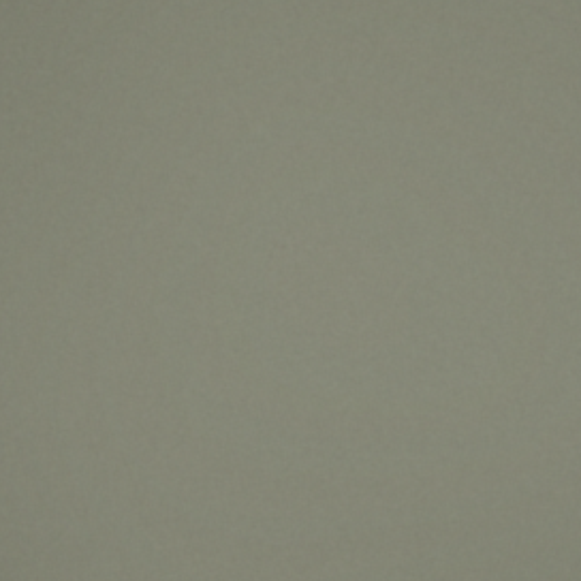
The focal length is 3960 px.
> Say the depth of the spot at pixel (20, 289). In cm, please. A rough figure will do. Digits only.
98
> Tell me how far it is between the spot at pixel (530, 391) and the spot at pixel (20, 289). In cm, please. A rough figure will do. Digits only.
14
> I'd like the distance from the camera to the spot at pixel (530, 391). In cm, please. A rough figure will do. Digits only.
92
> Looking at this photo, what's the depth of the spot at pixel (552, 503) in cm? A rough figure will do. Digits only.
93
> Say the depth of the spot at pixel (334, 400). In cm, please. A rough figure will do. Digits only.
95
